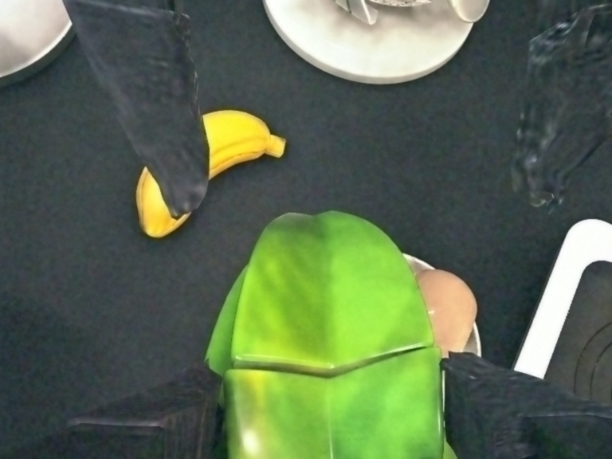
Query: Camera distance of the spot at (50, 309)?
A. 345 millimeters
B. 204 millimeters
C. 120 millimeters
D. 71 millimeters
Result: A
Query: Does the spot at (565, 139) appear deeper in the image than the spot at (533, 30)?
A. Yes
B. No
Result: B
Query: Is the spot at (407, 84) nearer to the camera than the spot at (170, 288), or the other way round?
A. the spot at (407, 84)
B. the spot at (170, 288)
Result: B
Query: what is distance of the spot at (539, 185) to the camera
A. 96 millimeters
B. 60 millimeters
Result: A
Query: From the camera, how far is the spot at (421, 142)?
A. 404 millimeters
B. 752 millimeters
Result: A
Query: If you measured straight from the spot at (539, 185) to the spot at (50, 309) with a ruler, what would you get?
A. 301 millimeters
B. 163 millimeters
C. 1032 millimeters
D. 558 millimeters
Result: A
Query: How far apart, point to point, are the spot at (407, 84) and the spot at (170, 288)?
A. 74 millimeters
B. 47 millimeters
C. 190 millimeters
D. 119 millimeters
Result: C
